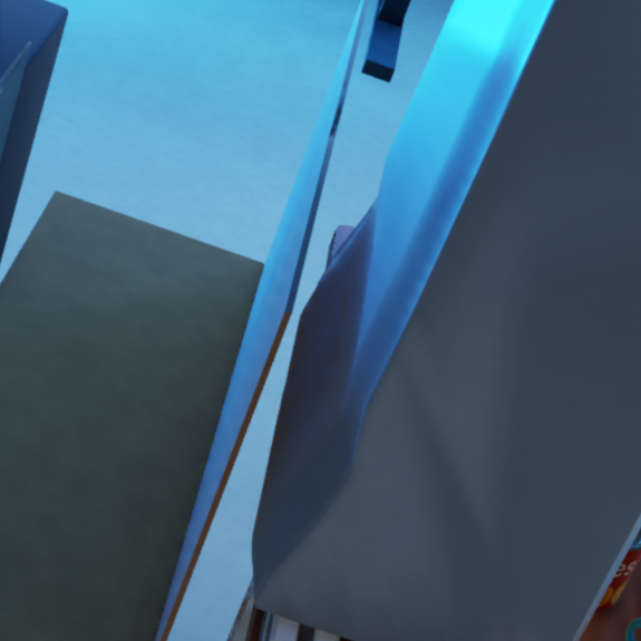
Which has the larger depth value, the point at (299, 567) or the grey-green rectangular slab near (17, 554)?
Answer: the grey-green rectangular slab near (17, 554)
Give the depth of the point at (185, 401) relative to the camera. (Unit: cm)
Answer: 137.2 cm
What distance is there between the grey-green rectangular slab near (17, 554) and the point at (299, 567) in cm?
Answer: 35.0 cm
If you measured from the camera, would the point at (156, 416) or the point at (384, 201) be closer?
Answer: the point at (384, 201)
